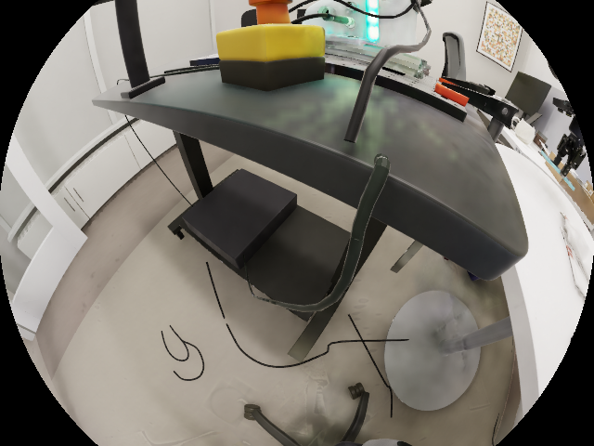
How far is the desk chair @ (456, 54) away from the stop button @ (270, 50)?
(1) 1215 mm
(2) 640 mm
(3) 2307 mm
(4) 337 mm
(1)
How far is pixel (148, 202) away from pixel (237, 229)?
(1) 2977 mm
(2) 886 mm
(3) 1988 mm
(4) 1327 mm
(2)
How far is pixel (145, 108) away from pixel (479, 133)?
(1) 334 mm
(2) 155 mm
(1)
